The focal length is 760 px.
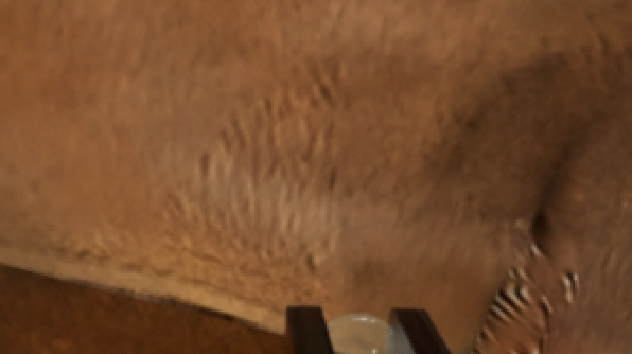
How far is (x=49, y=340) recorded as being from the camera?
21.2 centimetres

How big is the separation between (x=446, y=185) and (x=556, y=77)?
38 millimetres

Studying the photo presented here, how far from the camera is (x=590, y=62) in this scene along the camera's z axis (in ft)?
0.657

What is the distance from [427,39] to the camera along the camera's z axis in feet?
0.630

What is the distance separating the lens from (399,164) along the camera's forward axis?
0.201m

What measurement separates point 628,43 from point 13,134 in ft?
0.514

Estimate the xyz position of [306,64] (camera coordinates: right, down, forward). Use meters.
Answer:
(-0.003, -0.028, 0.191)

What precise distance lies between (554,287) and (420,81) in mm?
62

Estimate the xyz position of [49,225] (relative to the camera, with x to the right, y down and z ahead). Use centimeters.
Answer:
(-7.1, 1.3, 19.7)

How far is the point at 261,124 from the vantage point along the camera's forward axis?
0.195 m

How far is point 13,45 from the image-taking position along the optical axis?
186mm

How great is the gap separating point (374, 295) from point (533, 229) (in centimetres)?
4.7

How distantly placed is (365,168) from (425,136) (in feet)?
0.056

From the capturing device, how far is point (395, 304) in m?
0.205

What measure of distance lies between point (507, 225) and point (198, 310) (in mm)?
88

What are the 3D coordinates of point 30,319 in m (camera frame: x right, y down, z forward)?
(-0.082, 0.041, 0.210)

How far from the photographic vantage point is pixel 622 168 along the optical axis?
0.205 m

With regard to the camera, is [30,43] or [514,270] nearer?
[30,43]

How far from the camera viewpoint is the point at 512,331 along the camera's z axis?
20.4cm
